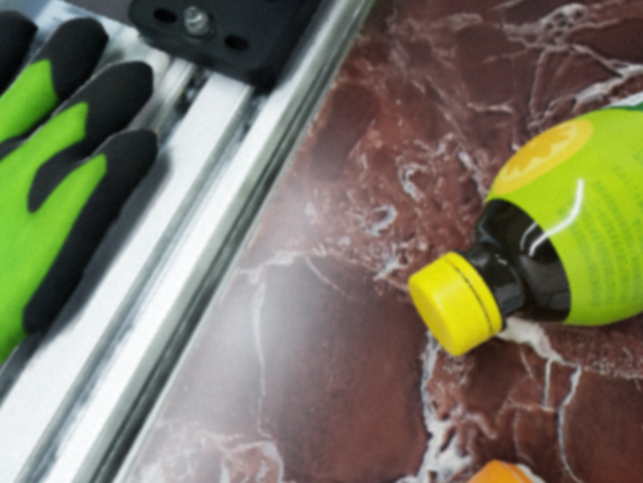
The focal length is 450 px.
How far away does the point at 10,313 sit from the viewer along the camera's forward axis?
17.5 cm

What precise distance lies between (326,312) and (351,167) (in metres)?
0.07

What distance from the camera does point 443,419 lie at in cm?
16.0

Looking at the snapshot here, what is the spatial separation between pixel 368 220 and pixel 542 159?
0.265 feet

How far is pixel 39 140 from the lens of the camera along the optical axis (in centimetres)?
19.5

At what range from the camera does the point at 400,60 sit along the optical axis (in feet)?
0.72

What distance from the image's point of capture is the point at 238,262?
192mm

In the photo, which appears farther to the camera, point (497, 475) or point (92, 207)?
point (92, 207)

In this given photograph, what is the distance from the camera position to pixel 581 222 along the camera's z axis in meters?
0.12

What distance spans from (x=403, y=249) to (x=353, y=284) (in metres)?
0.03

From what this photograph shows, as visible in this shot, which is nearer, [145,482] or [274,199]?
[145,482]

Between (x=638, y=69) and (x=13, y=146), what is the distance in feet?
0.90

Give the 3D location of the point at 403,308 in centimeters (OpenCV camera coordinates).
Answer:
(3.4, 2.8, 17.7)

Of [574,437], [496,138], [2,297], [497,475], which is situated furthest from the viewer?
[496,138]

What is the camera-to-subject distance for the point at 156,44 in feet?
0.74

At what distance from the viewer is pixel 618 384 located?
15.5cm

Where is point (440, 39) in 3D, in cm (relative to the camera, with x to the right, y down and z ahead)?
(5.9, -9.8, 22.0)

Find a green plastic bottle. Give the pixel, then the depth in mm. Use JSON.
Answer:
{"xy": [586, 190], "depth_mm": 115}
